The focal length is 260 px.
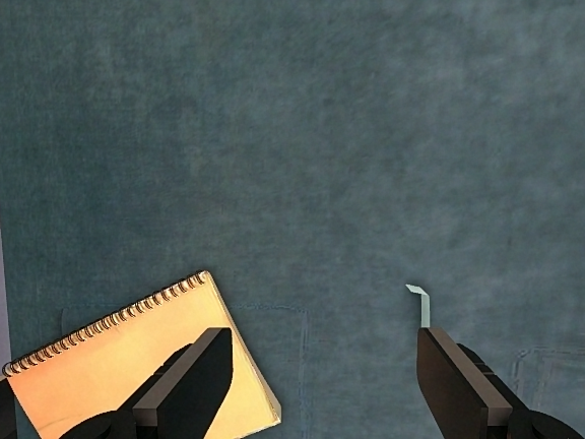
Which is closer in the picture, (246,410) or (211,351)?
(211,351)

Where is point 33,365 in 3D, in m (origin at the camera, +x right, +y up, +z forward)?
(-0.228, -0.131, 0.274)

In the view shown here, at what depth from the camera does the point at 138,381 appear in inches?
10.42

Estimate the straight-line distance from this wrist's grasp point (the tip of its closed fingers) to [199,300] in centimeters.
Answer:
18.2

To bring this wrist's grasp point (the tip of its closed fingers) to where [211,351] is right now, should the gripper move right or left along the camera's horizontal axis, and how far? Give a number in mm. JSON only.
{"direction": "left", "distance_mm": 35}

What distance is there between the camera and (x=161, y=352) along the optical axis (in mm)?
258

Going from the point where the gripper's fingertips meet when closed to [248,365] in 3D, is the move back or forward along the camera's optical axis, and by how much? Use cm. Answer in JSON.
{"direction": "forward", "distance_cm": 15.4}

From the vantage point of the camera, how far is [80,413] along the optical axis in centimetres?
27.6

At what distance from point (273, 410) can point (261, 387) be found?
0.078ft

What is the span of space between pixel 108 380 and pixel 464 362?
0.31 metres

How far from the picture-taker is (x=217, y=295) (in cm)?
24.9

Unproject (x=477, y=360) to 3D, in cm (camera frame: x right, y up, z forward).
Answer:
(5.5, -4.1, 6.9)

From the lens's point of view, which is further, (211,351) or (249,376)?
(249,376)

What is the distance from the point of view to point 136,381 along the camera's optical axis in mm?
265

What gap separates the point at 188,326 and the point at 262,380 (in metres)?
0.08

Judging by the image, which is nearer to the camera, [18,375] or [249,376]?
[249,376]

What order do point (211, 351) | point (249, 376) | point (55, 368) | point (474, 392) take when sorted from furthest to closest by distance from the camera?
point (55, 368)
point (249, 376)
point (211, 351)
point (474, 392)

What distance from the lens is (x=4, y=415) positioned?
0.48 metres

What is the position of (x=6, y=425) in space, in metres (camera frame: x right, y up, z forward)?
(-0.414, -0.306, 0.458)

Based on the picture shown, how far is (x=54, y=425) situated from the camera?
0.28 m

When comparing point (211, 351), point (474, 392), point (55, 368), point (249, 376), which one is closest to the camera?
point (474, 392)

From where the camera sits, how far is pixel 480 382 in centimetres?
5.6

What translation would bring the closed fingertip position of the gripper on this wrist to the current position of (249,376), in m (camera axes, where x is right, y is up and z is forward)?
(-0.047, -0.095, 0.154)

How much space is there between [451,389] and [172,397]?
0.219 feet

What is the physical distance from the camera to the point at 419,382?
0.08 metres

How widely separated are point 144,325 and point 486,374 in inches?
10.61
